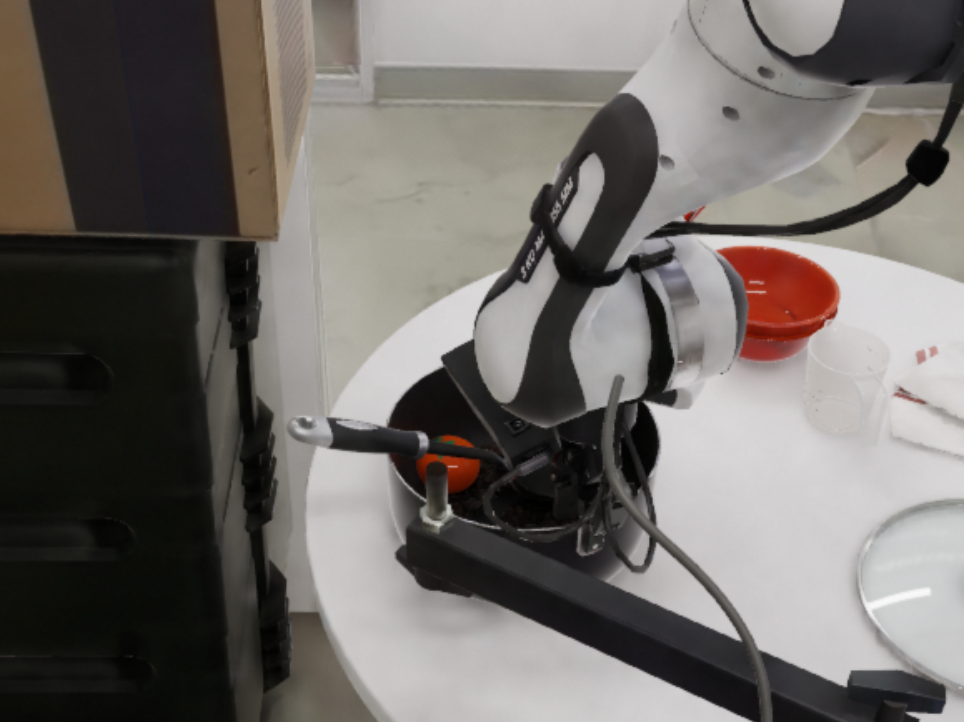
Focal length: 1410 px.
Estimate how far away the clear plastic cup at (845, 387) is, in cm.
144.9
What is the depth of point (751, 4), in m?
0.58
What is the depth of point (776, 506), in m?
1.34
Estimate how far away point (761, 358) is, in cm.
149.8
